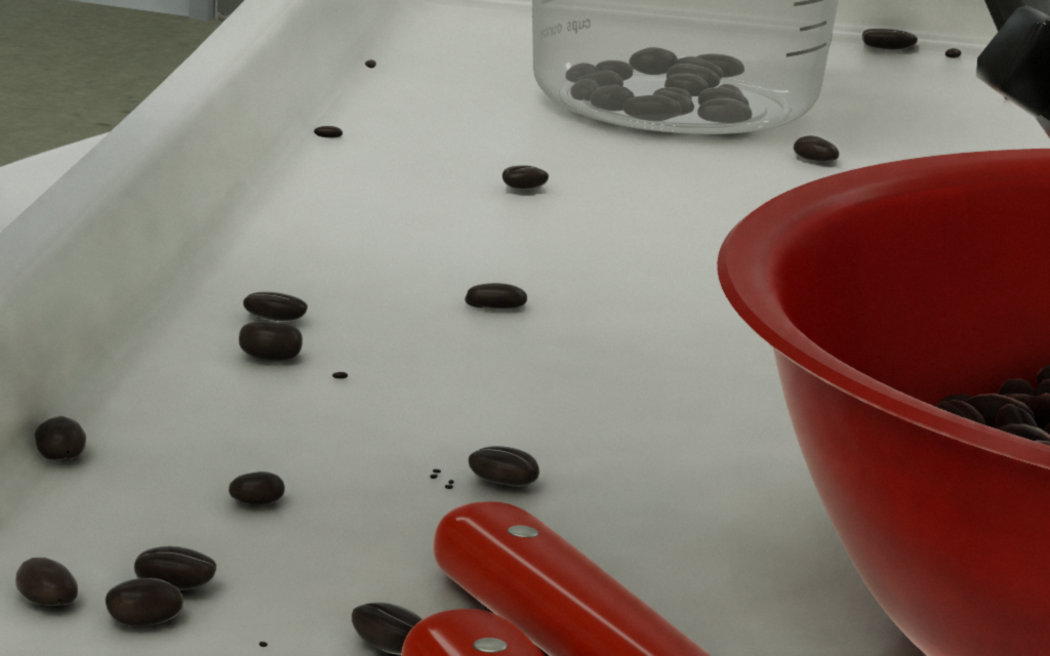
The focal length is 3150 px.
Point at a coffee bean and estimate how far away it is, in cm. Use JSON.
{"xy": [882, 36], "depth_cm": 81.7}
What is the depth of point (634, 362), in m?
0.569
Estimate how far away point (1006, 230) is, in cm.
49.8
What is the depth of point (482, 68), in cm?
77.4
